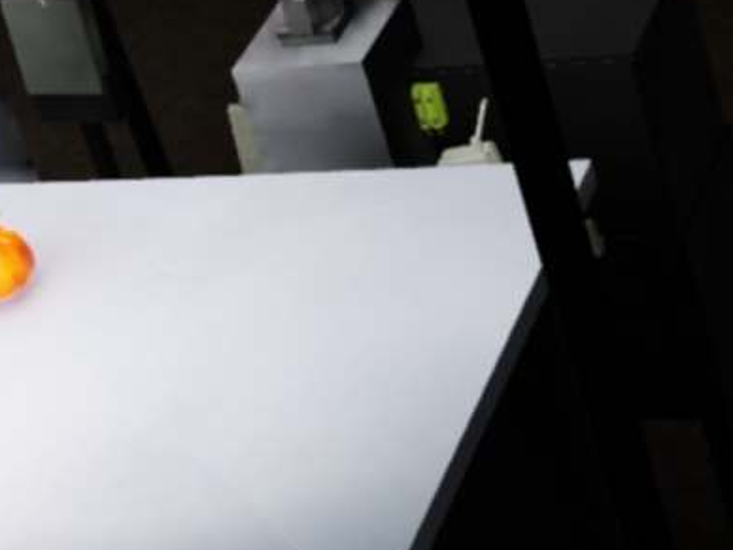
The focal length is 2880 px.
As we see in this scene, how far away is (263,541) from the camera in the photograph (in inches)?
84.20

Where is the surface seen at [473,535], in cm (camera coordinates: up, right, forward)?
(-27.6, 11.3, 306.5)

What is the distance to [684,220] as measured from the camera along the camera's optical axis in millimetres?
2891

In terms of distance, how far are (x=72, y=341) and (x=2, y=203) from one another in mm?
290

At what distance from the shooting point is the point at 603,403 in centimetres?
169.9

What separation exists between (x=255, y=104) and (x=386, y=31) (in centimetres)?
14.7

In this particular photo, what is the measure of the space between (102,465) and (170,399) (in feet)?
0.293

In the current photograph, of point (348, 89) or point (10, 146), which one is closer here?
point (348, 89)

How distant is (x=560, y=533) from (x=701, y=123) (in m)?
0.517

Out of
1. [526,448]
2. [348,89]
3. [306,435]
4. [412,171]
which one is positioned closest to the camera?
[306,435]

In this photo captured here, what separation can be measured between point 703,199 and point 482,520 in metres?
0.419

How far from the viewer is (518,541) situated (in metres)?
3.075

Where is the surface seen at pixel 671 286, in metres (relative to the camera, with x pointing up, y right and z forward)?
(-0.011, 0.307, 2.908)

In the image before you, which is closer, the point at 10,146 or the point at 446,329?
the point at 446,329

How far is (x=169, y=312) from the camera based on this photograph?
2.451 meters

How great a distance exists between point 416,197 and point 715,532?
87.7cm

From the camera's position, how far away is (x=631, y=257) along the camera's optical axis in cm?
290.3

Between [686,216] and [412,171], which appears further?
[686,216]

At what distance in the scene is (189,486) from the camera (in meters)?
2.224

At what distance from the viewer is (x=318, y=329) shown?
7.756 feet

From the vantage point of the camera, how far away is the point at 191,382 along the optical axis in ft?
7.705

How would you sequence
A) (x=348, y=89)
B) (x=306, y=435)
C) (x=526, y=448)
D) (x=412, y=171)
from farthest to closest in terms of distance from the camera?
(x=526, y=448), (x=348, y=89), (x=412, y=171), (x=306, y=435)

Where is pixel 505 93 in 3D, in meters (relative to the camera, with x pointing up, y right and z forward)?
(0.101, 0.077, 1.598)
